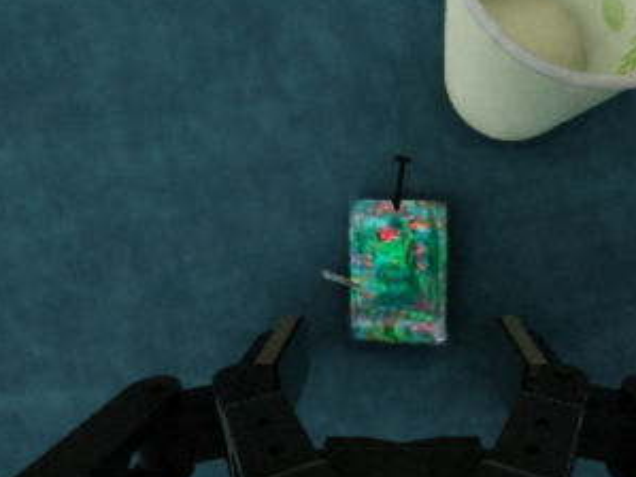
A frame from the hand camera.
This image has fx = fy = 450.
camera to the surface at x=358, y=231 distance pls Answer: 15.7cm
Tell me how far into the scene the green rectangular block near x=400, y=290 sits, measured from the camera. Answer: 15.4cm
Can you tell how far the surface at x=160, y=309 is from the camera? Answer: 18.4cm
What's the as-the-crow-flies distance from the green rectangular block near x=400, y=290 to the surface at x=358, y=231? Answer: 2.6cm
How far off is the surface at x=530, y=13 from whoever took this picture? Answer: 16.1cm
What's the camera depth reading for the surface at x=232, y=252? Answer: 18.0cm
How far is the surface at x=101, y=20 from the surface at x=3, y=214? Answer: 8.1cm
